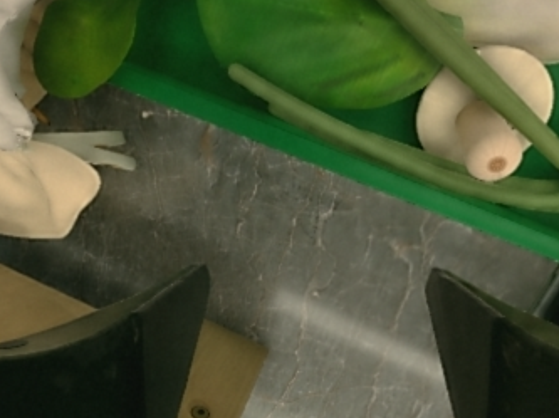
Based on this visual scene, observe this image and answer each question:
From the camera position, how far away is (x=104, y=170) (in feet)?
1.05

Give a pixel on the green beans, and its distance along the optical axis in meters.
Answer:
(474,67), 0.199 meters

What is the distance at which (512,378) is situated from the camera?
0.264ft

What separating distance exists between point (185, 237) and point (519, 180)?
9.59 inches

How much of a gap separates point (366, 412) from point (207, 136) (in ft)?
0.84

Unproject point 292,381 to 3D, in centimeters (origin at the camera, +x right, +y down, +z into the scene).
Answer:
(1.4, 14.8, 31.4)

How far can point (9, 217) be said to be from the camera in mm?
271

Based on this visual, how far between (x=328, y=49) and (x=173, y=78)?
0.12 meters

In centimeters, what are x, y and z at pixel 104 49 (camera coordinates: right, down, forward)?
(-9.0, -8.2, 22.7)

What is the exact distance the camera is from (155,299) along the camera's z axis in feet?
0.34

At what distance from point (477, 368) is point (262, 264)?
0.22m

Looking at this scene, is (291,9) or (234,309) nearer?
(291,9)

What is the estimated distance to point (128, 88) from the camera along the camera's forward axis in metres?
0.24

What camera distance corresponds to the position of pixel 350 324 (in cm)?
29.9

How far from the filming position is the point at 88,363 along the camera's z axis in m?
0.08

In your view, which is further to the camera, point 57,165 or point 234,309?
point 234,309

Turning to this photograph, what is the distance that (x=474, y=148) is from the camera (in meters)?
0.19
